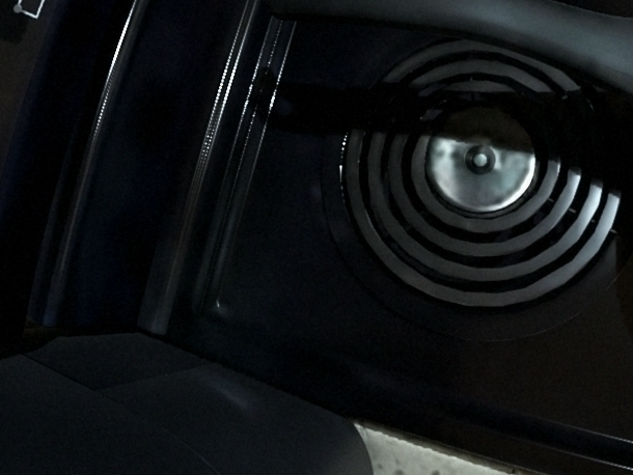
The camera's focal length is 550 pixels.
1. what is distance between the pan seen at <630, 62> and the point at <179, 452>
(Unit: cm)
23.1 cm.
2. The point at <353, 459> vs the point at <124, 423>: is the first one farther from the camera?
Yes.
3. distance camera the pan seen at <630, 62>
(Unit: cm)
18.4 cm.
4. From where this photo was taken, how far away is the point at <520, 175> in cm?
26.0 cm.
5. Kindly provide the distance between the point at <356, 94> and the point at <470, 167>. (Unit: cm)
7.8 cm.
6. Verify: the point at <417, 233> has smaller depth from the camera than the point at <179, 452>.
No.
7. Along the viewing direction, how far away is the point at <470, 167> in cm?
27.2 cm.
